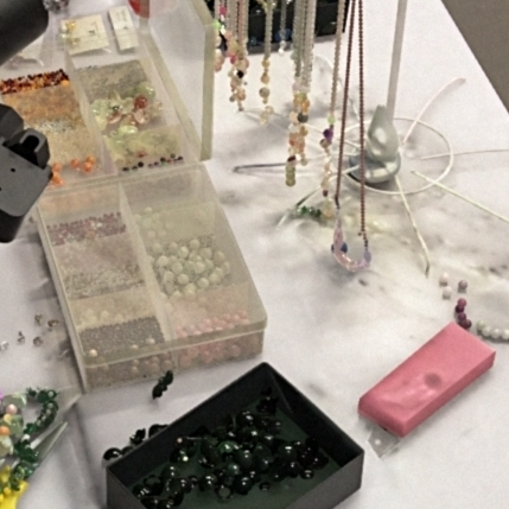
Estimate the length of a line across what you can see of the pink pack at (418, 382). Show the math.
Real size ≈ 4.2 cm
Edge pixels: (402, 362), (440, 408)
Size in pixels = √((440 - 402)² + (408 - 362)²) = 60 px
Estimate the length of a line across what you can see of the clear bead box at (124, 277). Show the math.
Real size ≈ 13.8 cm
Edge pixels: (57, 292), (240, 252)
Size in pixels = √((240 - 57)² + (292 - 252)²) = 187 px
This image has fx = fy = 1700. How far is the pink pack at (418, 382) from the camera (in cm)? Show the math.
Depth = focal length × real size / size in pixels = 1700 × 4.2 / 60 = 119.0 cm
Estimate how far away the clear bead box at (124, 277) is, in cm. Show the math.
Depth = focal length × real size / size in pixels = 1700 × 13.8 / 187 = 125.5 cm
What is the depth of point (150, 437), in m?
1.123
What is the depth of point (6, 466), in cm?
114.1
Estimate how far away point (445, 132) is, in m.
1.414
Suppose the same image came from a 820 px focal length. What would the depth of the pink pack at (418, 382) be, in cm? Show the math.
Depth = focal length × real size / size in pixels = 820 × 4.2 / 60 = 57.4 cm
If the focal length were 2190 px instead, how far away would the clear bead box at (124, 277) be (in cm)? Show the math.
Depth = focal length × real size / size in pixels = 2190 × 13.8 / 187 = 161.6 cm
